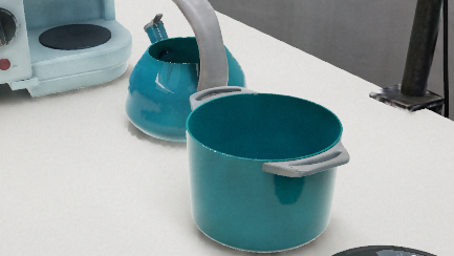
the teal pot seen at (x=251, y=151) width, estimated: 106 millimeters.
the teal pot seen at (x=251, y=151) camera range: 584 millimeters.
